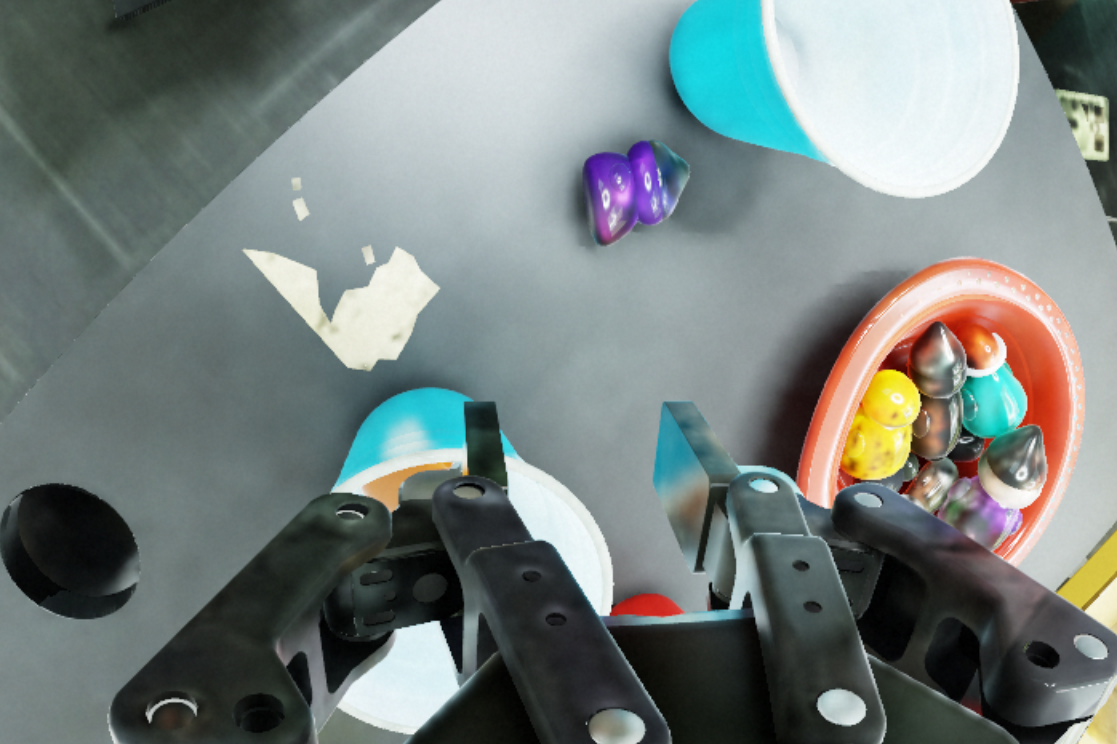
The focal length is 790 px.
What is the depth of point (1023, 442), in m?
0.29
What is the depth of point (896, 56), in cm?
23.6
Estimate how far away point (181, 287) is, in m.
0.30
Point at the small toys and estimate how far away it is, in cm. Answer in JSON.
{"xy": [967, 511], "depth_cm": 31.3}
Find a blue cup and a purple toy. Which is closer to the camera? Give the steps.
Blue cup: pixel (885, 80), depth: about 24.4 cm
Purple toy: pixel (640, 180), depth: about 28.2 cm
Comparison: 24.4 < 28.2
Closer: blue cup
